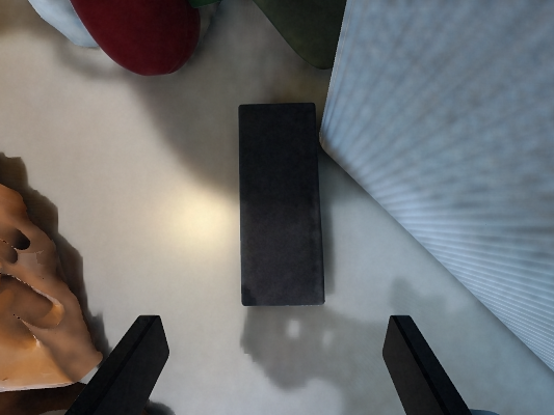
- Say whether the spot at column 95, row 378 sits closer to the lens than the dark gray block at column 282, row 155 does.
- yep
- How far would I have to move to get from the spot at column 379, row 275 to the dark gray block at column 282, row 155 in a straight line? Use a full sentence.
- The distance separating the spot at column 379, row 275 and the dark gray block at column 282, row 155 is roughly 10.9 cm.
- So how far away from us is the spot at column 402, row 128 in this picture? Use a full sentence.
- Along the camera's viewing axis, the spot at column 402, row 128 is 8.1 cm out.
- How much distance separates the camera from the spot at column 547, row 407? Use a full sentence.
- The distance between the lens and the spot at column 547, row 407 is 14.6 cm.
- Distance of the spot at column 546, row 387 from the lens? Use a full sentence.
- Looking through the camera, the spot at column 546, row 387 is about 14.7 cm away.
- Give me the depth of the spot at column 328, row 0. Use a full sentence.
- The camera is separated from the spot at column 328, row 0 by 14.4 cm.
- whats closer to the camera the spot at column 379, row 275 or the spot at column 302, row 251
Use a full sentence.
- In the depth comparison of the spot at column 379, row 275 and the spot at column 302, row 251, the closer one is the spot at column 302, row 251.
